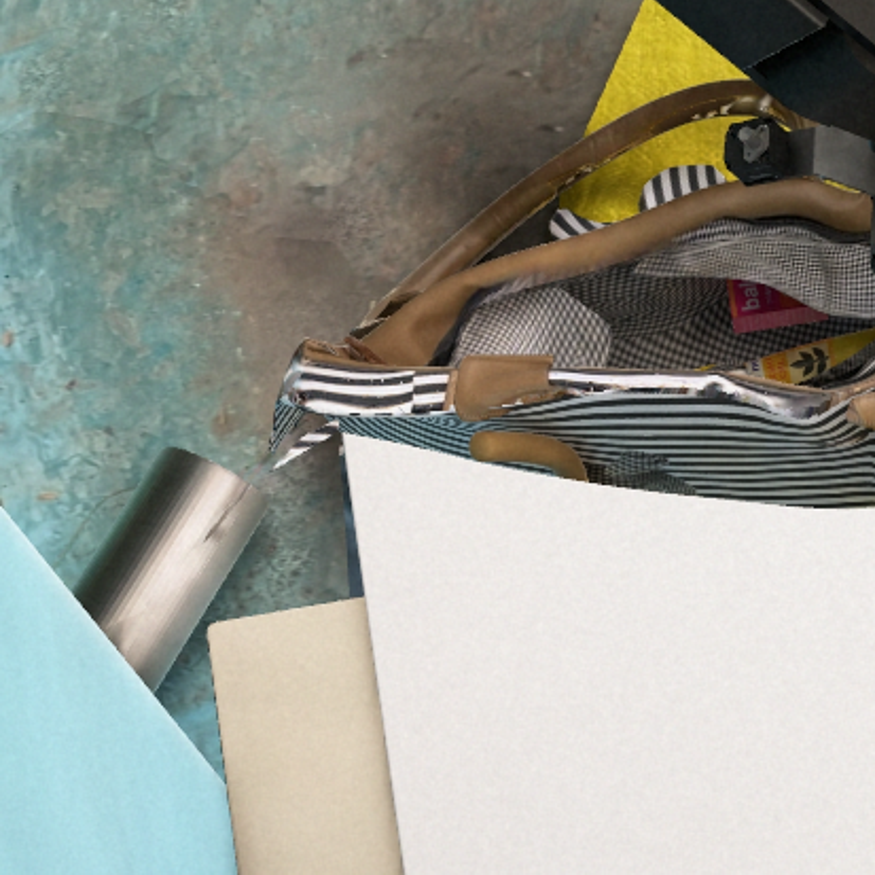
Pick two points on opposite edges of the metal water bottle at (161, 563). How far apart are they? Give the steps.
Actual size ≈ 6.9 cm
Endpoints: (108, 530), (213, 596)
Size in the image = sqrt((213 - 108)^2 + (596 - 530)^2) = 124 px
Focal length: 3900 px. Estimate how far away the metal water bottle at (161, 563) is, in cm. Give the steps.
Depth = focal length * actual size / size in the image = 3900 * 6.9 / 124 = 217.0 cm
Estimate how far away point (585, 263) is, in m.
2.111
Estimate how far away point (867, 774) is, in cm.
136.2
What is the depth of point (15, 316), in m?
2.272
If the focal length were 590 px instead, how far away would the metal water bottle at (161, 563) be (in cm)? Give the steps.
Depth = focal length * actual size / size in the image = 590 * 6.9 / 124 = 32.8 cm
